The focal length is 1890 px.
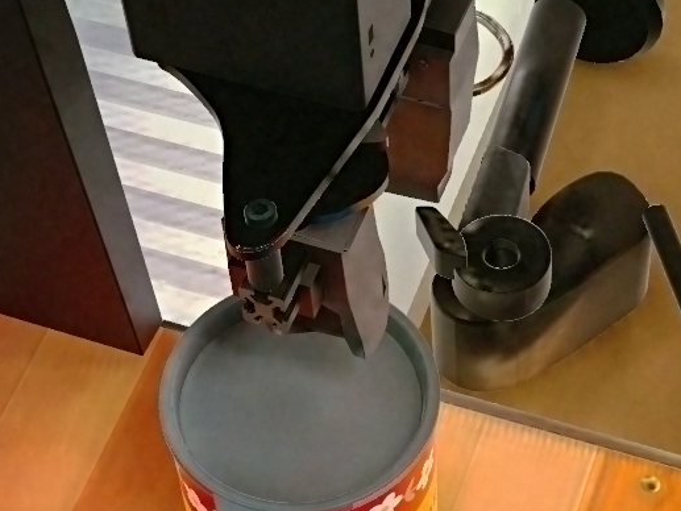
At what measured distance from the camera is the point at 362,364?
425mm

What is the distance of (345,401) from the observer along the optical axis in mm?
420

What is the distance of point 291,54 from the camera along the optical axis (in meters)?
0.350

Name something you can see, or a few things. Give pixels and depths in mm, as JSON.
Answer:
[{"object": "metal rings", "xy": [477, 87], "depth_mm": 538}, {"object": "black jointed gadget", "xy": [544, 303], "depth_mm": 565}]

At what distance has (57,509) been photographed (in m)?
0.467

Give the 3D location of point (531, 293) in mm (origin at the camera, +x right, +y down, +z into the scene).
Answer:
(56, 11, 554)

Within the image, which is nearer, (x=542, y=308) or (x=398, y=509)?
(x=398, y=509)

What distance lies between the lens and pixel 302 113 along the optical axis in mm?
357

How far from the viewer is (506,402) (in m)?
0.590

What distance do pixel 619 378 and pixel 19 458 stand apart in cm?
20.6

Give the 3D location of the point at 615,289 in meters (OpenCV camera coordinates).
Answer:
(0.085, 0.010, 0.586)

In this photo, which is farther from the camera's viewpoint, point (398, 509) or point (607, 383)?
point (607, 383)

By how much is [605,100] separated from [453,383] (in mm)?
131

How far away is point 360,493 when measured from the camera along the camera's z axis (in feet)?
1.306

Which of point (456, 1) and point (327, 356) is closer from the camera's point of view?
point (456, 1)

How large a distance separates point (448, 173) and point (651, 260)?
0.210 metres

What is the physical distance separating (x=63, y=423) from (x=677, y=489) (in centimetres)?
15.5

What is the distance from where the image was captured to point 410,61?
395mm
